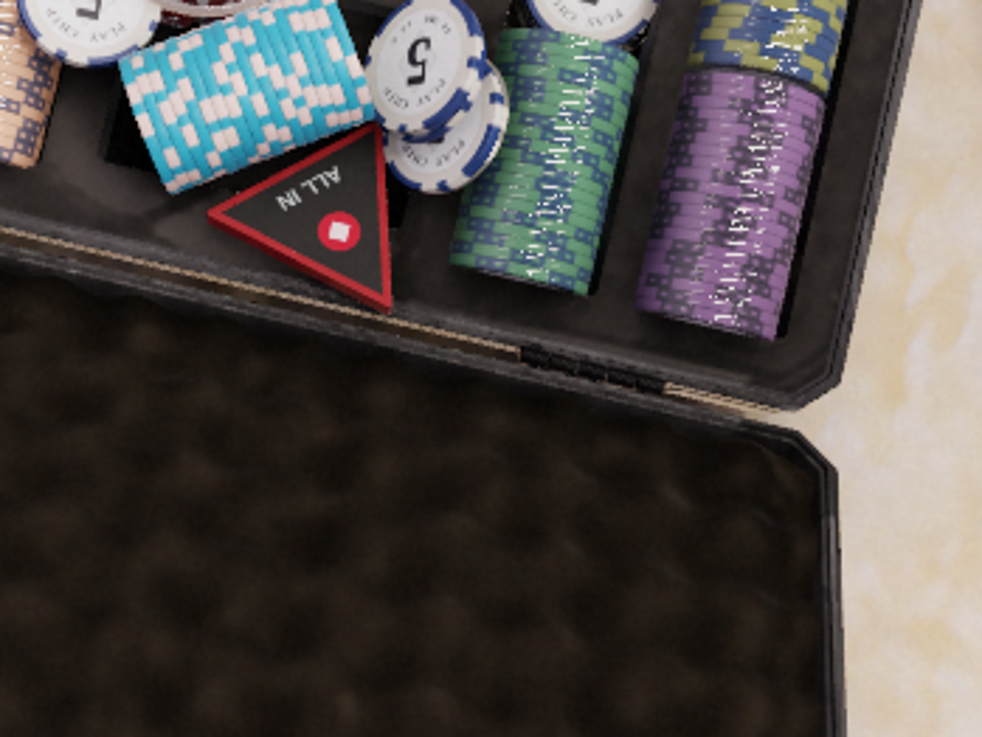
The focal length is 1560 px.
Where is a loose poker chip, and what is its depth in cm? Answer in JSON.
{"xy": [102, 9], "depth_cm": 42.4}
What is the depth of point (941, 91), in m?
0.482
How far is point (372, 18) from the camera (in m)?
0.445
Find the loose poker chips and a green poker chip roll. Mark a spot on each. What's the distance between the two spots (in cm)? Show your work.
Loose poker chips: pixel (415, 49), depth ≈ 42.3 cm
Green poker chip roll: pixel (566, 167), depth ≈ 41.2 cm
Offset in the image plane ≈ 5.1 cm
Depth offset = 42.3 - 41.2 = 1.1 cm
Total distance = √(offset in the image plane² + depth offset²) = √(5.1² + 1.1²) = 5.2 cm
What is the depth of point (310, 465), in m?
0.402
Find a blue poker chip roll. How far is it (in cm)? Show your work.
Location: (209, 113)
Edge pixels: (140, 128), (353, 48)
Size in the image = √((353 - 140)² + (128 - 48)²) = 228 px
Real size ≈ 5.9 cm
Depth = focal length · real size / size in the image = 1560 · 5.9 / 228 = 40.4 cm
